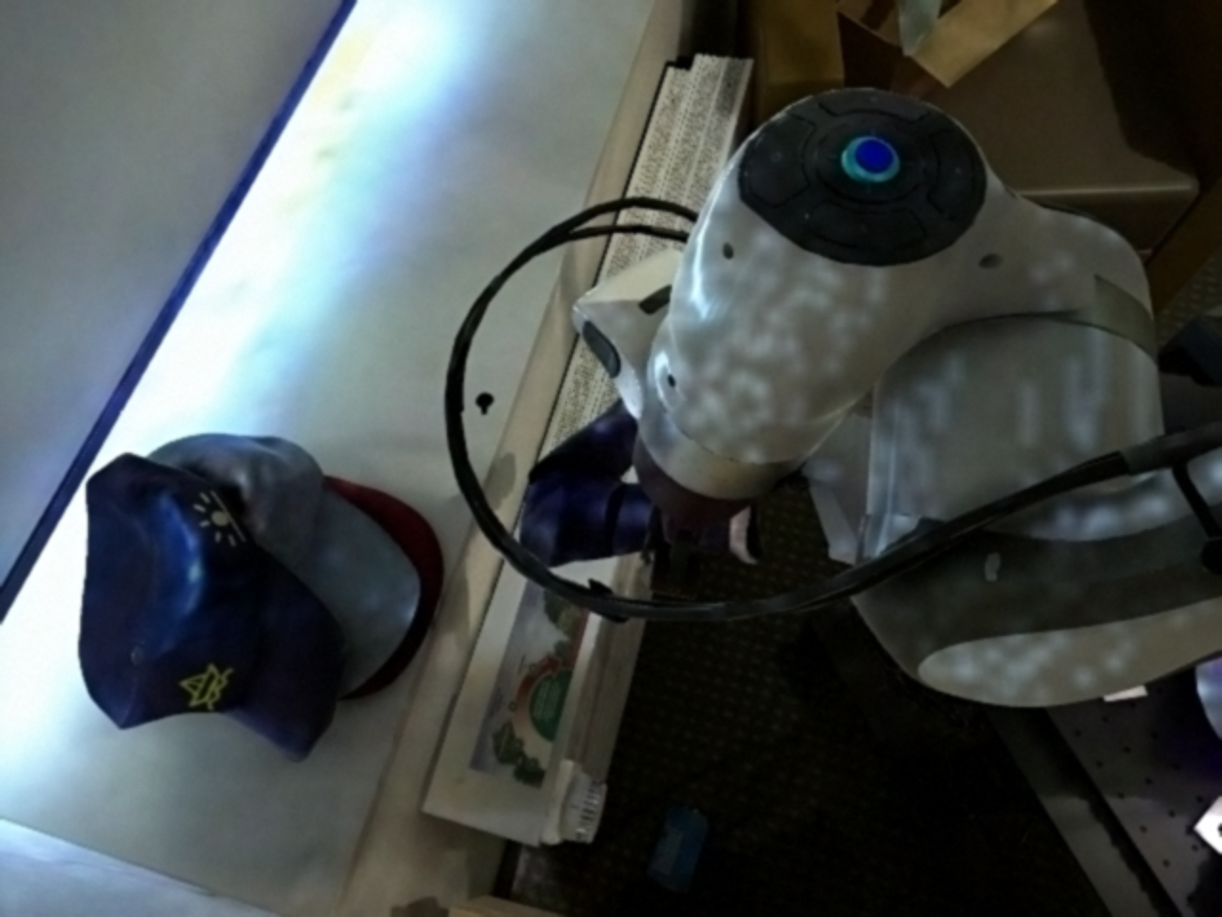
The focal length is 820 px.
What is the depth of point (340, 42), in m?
1.027
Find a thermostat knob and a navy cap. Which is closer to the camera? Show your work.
Thermostat knob: at (571, 828), depth ≈ 80.5 cm
Navy cap: at (270, 669), depth ≈ 61.6 cm
Comparison: 61.6 < 80.5
Answer: navy cap
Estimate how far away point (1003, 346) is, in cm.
26.7
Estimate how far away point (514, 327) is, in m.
0.828
